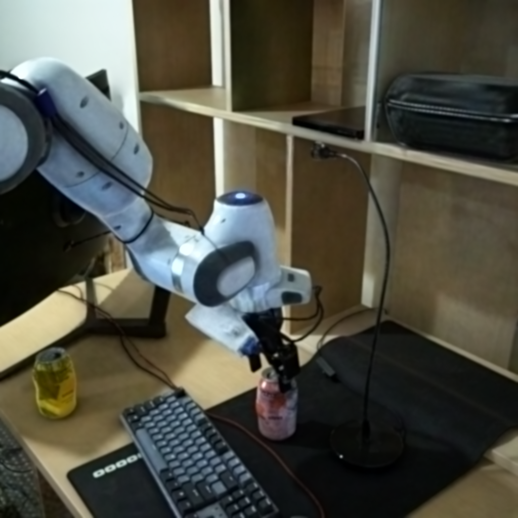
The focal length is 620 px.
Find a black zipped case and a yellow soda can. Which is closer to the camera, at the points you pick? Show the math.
Black zipped case: pixel (461, 112), depth ≈ 92.3 cm
Yellow soda can: pixel (50, 380), depth ≈ 111.7 cm
Depths: 92.3 < 111.7
Answer: black zipped case
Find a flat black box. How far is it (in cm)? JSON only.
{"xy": [322, 121], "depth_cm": 115.9}
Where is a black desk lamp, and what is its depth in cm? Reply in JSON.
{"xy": [382, 452], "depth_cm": 102.7}
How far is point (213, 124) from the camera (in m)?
1.82
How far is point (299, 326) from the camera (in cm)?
140.6
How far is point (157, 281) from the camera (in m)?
0.90
